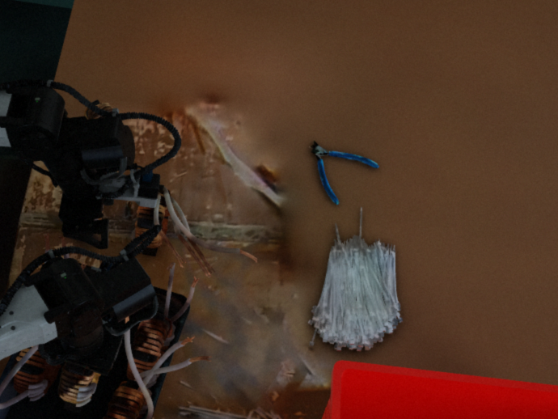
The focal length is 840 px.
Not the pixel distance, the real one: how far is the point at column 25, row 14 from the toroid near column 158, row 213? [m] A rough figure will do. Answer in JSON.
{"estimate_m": 1.7}

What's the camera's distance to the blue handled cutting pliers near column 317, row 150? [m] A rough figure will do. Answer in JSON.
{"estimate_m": 1.7}

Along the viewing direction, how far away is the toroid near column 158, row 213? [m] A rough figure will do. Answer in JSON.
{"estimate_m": 1.4}

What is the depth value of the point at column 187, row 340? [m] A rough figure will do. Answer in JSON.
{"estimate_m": 1.2}

